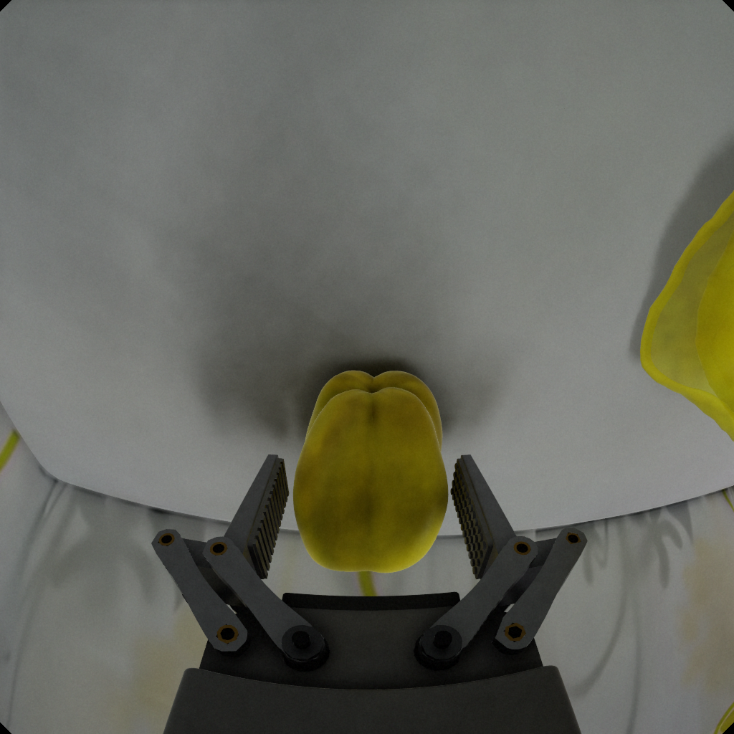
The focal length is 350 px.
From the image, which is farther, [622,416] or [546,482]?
[546,482]

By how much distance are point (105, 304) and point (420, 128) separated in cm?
15.6

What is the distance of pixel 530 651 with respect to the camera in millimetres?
65

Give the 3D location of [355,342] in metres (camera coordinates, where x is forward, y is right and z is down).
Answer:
(0.152, -0.005, -0.011)

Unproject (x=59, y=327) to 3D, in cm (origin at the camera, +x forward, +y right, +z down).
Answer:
(13.9, -16.8, -2.1)

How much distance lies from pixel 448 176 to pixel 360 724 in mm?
158

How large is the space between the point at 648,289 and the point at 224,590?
8.92 inches

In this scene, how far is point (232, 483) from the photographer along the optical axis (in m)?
0.22

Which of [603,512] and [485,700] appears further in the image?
[603,512]

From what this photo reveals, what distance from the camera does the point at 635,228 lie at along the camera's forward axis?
0.383ft

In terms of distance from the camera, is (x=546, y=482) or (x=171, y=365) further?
(x=546, y=482)

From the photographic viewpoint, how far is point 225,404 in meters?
0.17

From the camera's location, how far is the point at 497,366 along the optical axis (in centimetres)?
16.2

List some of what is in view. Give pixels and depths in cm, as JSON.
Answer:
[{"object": "yellow pepper", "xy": [378, 472], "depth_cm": 12.2}]

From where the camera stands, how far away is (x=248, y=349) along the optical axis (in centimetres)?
15.3

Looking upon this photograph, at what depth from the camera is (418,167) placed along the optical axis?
0.354ft

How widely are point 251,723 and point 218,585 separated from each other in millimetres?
59

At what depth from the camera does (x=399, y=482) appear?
0.12 meters
